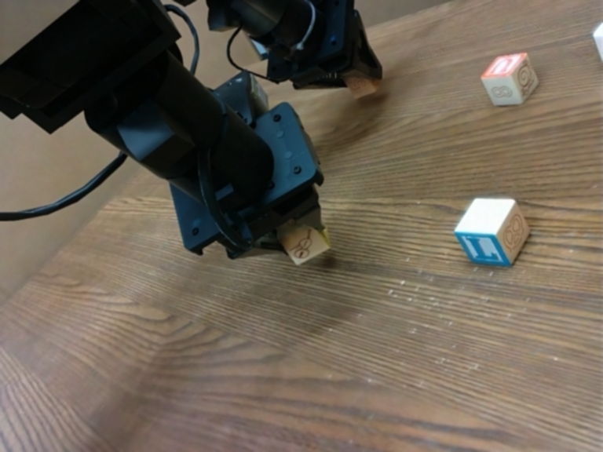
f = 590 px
Prompt: Is the alphabet block near (504, 77) nearer to the camera than pixel (577, 149), or the other way round?
[A] the alphabet block near (504, 77)
[B] pixel (577, 149)
Response: [B] pixel (577, 149)

Prompt: What's the front-to-back distance from pixel (195, 119) to pixel (341, 213), relative to the camera?
[A] 53 mm
[B] 86 mm
[C] 138 mm
[D] 223 mm
Response: [D] 223 mm

Prompt: Measure the straight-line distance from pixel (250, 316) to the alphabet block near (504, 77).
[A] 93 mm
[B] 289 mm
[C] 509 mm
[D] 164 mm
Response: [B] 289 mm

Prompt: Say the depth of pixel (443, 309).
[A] 733 mm
[B] 96 mm
[C] 189 mm
[D] 372 mm
Response: [D] 372 mm

